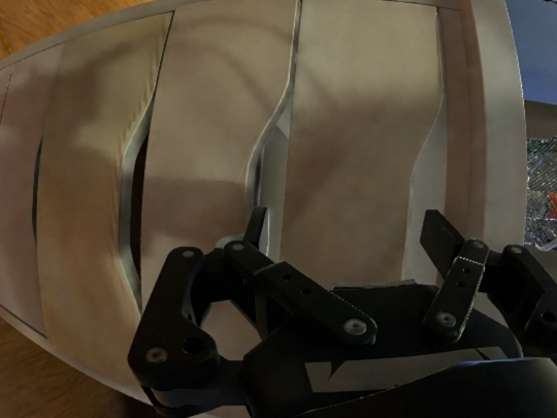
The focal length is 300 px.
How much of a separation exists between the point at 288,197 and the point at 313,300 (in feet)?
0.37

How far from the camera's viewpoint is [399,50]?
167 millimetres

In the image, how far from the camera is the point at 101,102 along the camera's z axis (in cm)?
21.2

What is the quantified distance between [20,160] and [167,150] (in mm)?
226

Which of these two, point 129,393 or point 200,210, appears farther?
point 129,393

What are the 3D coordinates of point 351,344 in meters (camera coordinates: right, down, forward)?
(0.017, 0.033, 0.066)

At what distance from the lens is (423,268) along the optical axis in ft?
0.66

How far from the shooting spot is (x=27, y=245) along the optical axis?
249 mm

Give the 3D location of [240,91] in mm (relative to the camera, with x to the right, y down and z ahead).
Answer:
(-25, -76, 183)

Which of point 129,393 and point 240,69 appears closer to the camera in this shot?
point 240,69

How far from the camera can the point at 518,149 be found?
137mm

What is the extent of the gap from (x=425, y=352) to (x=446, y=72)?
0.584 ft

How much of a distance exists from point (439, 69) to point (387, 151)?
0.07 m

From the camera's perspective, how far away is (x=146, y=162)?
0.655 ft

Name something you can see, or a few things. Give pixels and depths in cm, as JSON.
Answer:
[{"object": "closed drawer", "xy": [335, 190], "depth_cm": 18.0}]

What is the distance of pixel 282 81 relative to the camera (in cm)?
17.8

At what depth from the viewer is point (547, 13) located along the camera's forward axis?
69.0 centimetres

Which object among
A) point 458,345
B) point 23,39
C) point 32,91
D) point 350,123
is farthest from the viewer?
point 23,39
